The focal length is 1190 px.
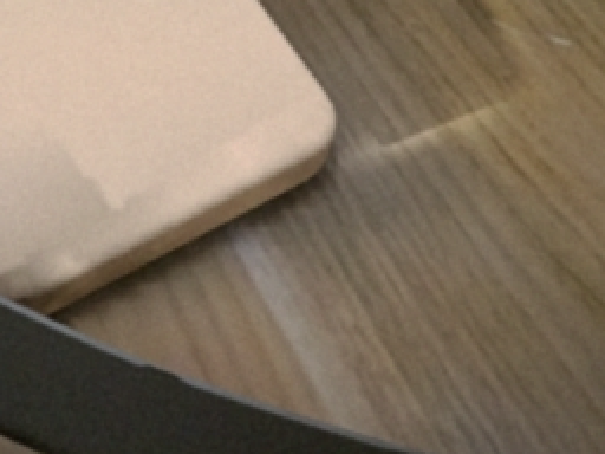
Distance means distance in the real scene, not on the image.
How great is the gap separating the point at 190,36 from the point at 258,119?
30 mm

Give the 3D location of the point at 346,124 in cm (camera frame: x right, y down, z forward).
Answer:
(1.1, -2.7, 30.9)

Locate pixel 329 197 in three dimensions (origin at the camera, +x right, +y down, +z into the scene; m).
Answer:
(0.007, -0.007, 0.296)

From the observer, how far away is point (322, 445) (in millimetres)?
207

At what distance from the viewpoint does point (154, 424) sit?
20.4 centimetres

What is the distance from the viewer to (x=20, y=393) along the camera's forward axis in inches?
7.88

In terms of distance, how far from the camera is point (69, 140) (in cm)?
27.3

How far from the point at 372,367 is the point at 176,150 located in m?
0.068

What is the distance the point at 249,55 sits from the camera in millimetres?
296

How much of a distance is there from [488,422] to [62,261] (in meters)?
0.102

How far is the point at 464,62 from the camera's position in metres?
0.327

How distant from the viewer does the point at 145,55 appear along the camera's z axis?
0.290 metres

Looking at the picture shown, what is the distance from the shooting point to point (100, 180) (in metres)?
0.269

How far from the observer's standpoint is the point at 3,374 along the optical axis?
0.659 feet

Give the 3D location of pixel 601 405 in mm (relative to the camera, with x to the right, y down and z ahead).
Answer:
(68, 41, 280)
